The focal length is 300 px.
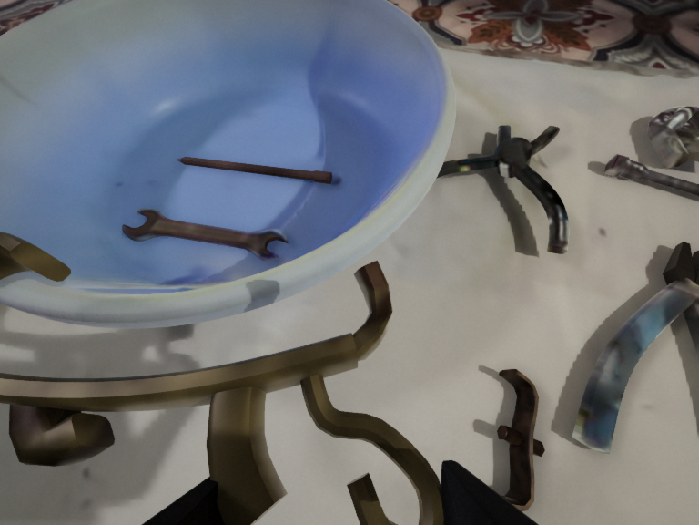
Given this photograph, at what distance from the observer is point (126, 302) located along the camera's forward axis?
0.391 ft

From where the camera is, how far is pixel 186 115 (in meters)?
0.301

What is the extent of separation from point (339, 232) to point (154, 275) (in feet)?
0.447

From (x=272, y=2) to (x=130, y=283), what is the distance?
0.890 ft

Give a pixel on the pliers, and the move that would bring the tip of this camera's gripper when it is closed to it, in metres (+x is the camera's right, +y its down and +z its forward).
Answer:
(630, 347), offset (0.169, -0.002, 0.107)

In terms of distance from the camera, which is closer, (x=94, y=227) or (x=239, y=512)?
(x=239, y=512)

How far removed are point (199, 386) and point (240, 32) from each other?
0.337 m

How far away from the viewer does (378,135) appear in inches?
10.27

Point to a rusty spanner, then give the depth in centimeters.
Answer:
(255,237), 22.2 centimeters

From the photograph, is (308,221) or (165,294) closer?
(165,294)

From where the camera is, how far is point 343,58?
0.272 metres

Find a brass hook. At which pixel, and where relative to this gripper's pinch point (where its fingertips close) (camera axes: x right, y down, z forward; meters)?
(247, 488), offset (-0.018, -0.007, -0.008)

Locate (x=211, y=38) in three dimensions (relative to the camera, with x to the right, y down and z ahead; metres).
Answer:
(-0.132, -0.213, 0.283)

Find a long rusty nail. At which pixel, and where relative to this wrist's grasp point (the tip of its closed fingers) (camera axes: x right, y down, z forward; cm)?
(267,170), offset (-6.8, -13.1, 18.7)

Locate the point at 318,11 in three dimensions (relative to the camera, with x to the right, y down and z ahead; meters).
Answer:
(-0.028, -0.223, 0.263)

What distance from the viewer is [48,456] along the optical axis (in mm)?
65

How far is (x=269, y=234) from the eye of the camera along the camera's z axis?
223 millimetres

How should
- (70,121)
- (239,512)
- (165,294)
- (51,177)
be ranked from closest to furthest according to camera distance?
(239,512) < (165,294) < (51,177) < (70,121)

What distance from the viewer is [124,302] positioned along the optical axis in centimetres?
11.9

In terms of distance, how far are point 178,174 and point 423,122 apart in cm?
21.3

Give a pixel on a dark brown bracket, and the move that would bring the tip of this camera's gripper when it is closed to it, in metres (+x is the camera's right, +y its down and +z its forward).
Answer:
(524, 490), offset (0.088, 0.059, 0.077)

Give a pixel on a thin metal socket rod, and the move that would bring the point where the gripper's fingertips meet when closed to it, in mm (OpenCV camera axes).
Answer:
[613,167], offset (226, -132, 181)

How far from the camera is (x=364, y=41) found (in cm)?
25.2
